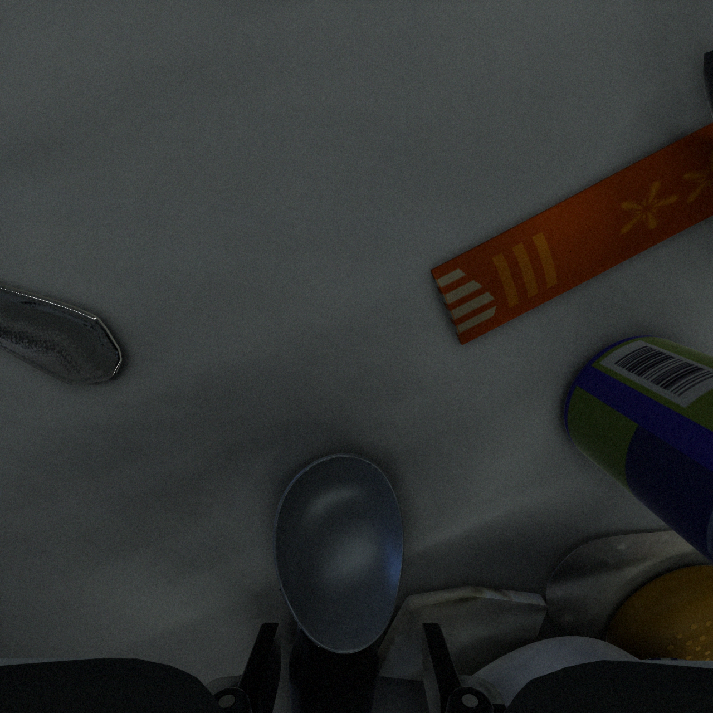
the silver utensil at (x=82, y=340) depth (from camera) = 120 millimetres
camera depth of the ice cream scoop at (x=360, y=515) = 154 millimetres
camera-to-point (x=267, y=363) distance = 135 millimetres
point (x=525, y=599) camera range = 186 millimetres
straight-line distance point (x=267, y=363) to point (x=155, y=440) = 45 millimetres
